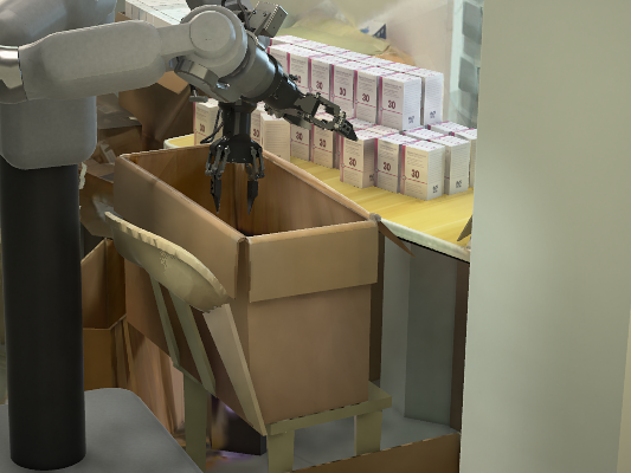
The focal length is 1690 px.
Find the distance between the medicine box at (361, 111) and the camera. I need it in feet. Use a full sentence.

From the lens, the medicine box at (361, 111) is about 10.6 feet away.

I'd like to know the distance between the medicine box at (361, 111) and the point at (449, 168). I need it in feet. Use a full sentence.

The distance from the medicine box at (361, 111) to the point at (449, 168) is 0.8 feet.

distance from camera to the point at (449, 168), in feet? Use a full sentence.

Along the camera's viewing axis, the point at (449, 168) is 10.1 feet out.

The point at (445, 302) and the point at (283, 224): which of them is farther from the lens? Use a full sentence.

Between the point at (283, 224) and the point at (445, 302), the one that lies farther from the camera is the point at (445, 302).

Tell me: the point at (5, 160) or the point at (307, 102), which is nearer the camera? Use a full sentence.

Comparing how far the point at (5, 160) and the point at (307, 102) are from the camera, the nearer is the point at (307, 102).

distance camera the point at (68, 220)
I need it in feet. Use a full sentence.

The camera sees the point at (68, 220) at a depth of 8.9 feet.

